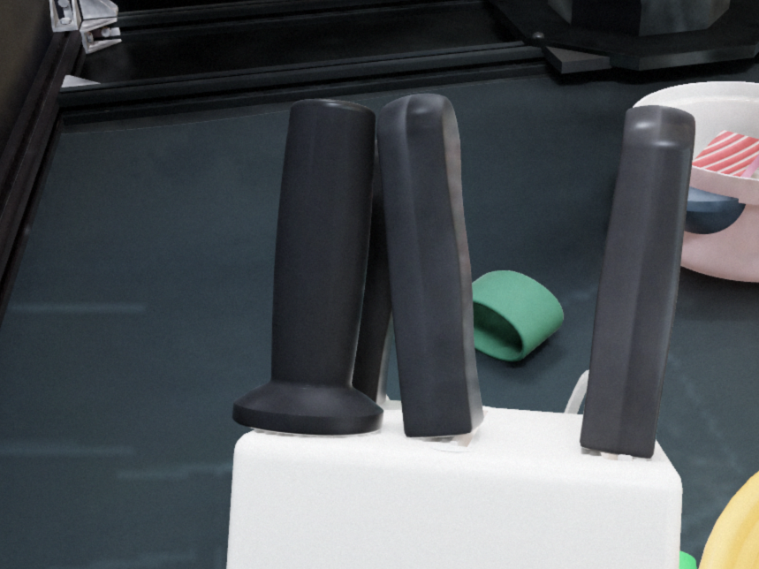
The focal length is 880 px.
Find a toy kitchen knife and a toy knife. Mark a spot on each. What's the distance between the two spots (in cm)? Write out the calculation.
Toy kitchen knife: pixel (421, 229), depth ≈ 13.9 cm
Toy knife: pixel (638, 303), depth ≈ 13.3 cm
Gap in the image plane ≈ 3.5 cm
Depth gap = 13.9 − 13.3 = 0.6 cm
Total distance = √(gap in the image plane² + depth gap²) = √(3.5² + 0.6²) = 3.6 cm
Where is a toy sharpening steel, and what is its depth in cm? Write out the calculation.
Position in the image: (305, 219)
Edge pixels: (306, 435), (332, 100)
Span in pixels = √((332 − 306)² + (435 − 100)²) = 336 px
True span ≈ 5.3 cm
Depth = focal length × true span ÷ span in pixels = 880 × 5.3 ÷ 336 = 13.9 cm
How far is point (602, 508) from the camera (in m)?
0.13
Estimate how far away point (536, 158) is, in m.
0.52
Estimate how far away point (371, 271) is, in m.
0.17
